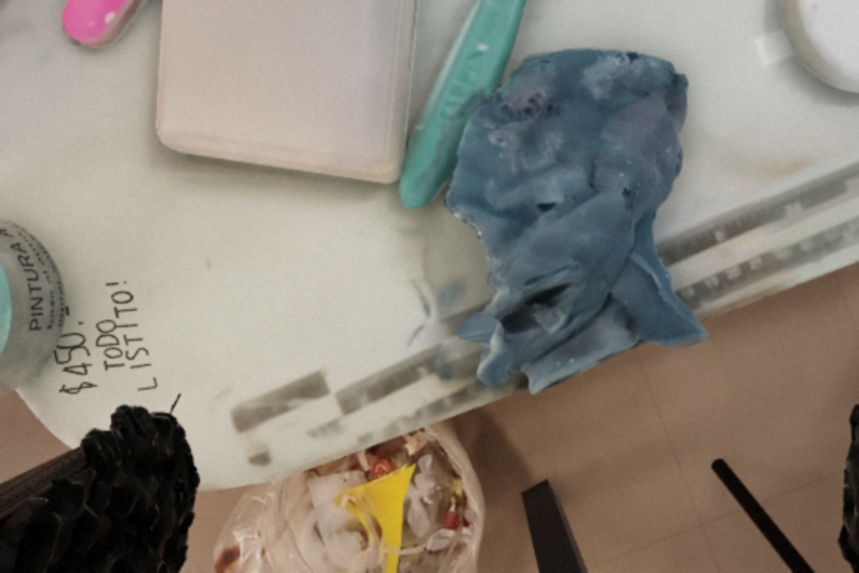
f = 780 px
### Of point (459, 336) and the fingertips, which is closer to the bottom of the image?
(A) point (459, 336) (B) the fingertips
B

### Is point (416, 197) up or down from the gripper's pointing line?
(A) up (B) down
B

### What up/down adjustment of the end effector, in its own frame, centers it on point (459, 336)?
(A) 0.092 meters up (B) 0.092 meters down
B

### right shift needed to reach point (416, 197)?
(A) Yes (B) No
B

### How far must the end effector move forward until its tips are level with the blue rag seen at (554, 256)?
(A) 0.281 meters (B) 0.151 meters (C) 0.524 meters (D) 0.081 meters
B

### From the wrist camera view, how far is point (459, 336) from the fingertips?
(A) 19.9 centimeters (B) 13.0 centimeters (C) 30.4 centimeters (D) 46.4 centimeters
A

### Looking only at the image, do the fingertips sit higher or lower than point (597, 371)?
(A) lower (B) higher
A

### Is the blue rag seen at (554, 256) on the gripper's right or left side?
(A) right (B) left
A

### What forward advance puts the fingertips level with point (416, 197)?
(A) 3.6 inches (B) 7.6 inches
B

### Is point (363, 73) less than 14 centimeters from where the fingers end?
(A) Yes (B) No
B

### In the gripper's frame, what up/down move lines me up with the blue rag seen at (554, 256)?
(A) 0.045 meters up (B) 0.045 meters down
B

